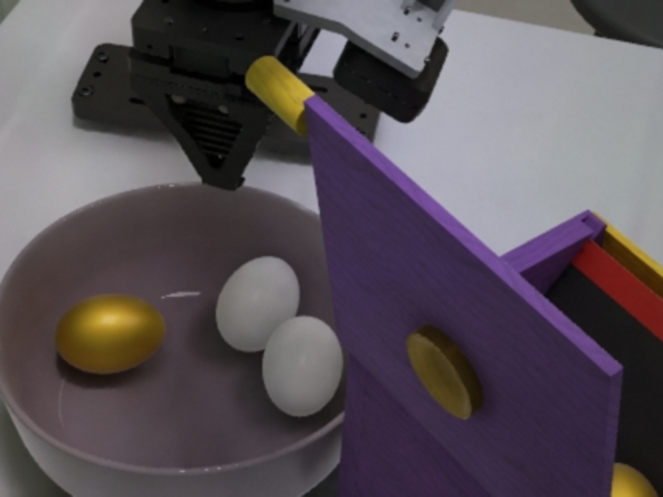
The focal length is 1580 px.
What is the distance between the white egg at 275,298 and the gold egg at 100,325, measured point to point (cm)? Don't use digits.
ten centimetres
does the gold egg at 100,325 exceed 210 centimetres in distance from the camera
Yes or no?
no
Say which is more distant from the camera: the white egg at 275,298 or the spot at pixel 331,219.
the white egg at 275,298
